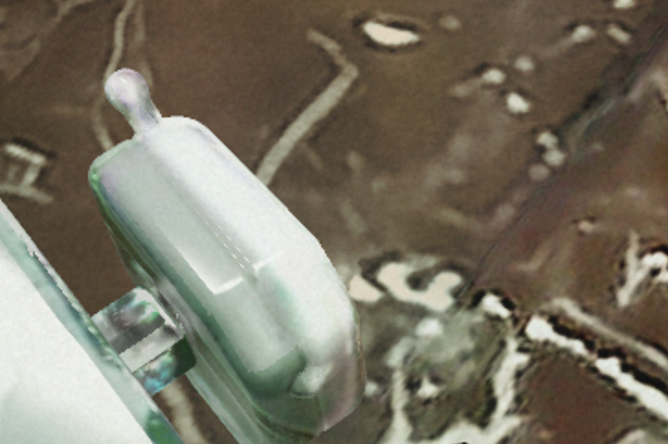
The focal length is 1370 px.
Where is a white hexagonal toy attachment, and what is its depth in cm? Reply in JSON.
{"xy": [186, 189], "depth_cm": 19.2}
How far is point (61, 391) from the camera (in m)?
0.160
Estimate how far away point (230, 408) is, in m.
0.212
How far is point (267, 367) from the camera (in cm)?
18.5
